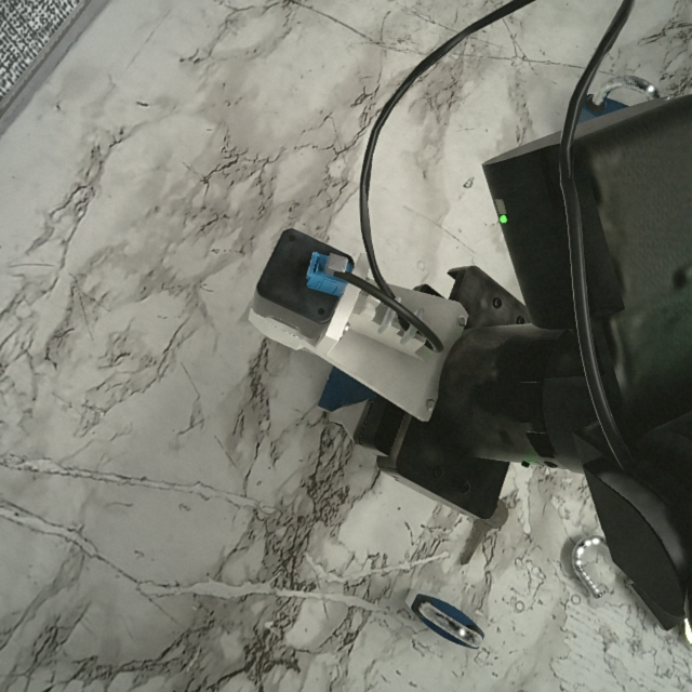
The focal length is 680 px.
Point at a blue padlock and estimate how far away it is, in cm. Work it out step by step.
Position in the image: (447, 621)
Endpoints: (435, 632), (454, 605)
Apparent size = sqrt((454 - 435)^2 + (632 - 605)^2) = 33 px
True size: about 1.6 cm
Depth = focal length * true size / apparent size = 680 * 1.6 / 33 = 33.0 cm
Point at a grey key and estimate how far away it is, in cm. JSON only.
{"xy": [482, 524], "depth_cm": 37.7}
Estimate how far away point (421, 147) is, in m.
0.441
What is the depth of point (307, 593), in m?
0.371
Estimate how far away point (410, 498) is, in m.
0.384
